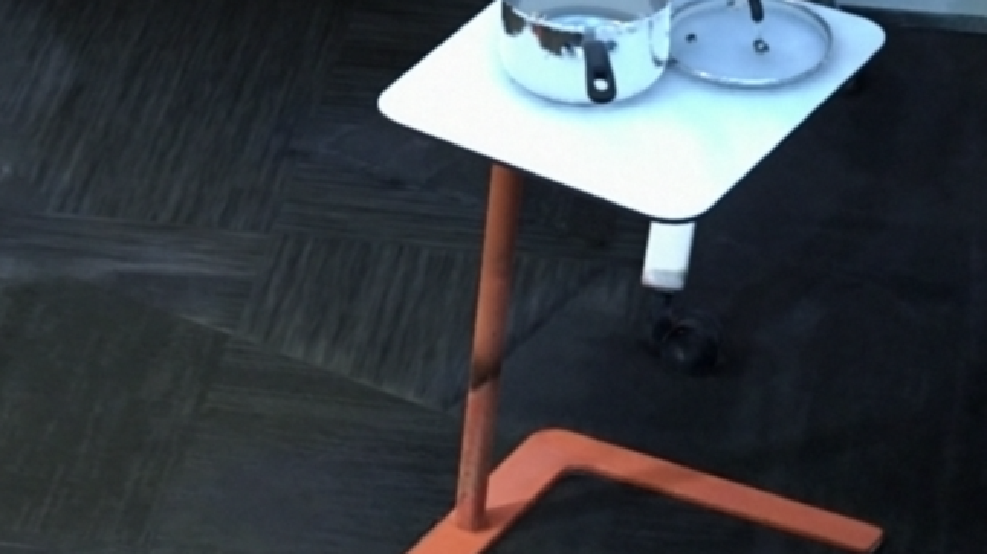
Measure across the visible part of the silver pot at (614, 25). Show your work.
True size ~ 15.8 cm
Opposite edges: (501, 20), (668, 20)
Size in pixels = 668 - 501 = 167 px
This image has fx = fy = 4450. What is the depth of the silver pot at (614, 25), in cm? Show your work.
Depth = focal length * true size / size in pixels = 4450 * 15.8 / 167 = 421.0 cm
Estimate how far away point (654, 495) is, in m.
4.726
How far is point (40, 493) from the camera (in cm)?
475.5
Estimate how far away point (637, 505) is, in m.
4.710
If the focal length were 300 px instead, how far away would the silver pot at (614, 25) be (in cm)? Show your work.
Depth = focal length * true size / size in pixels = 300 * 15.8 / 167 = 28.4 cm
